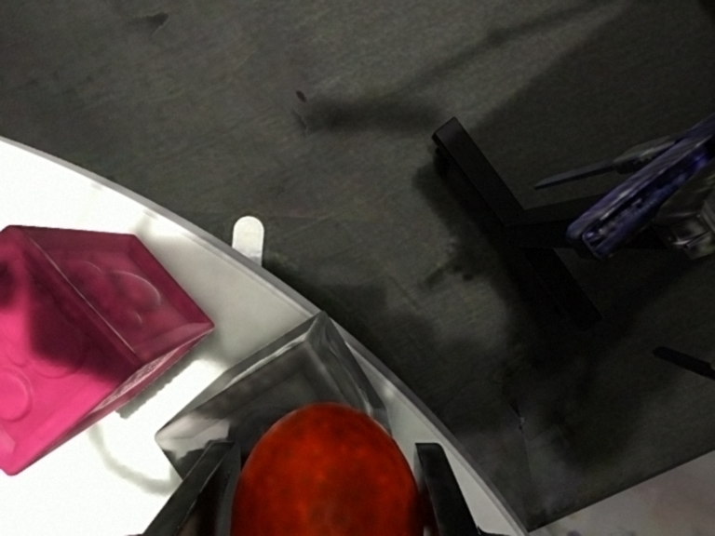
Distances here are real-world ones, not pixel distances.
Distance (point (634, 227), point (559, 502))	109.4 cm
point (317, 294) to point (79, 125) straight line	74.7 cm
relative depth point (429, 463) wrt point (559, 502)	-85.8 cm
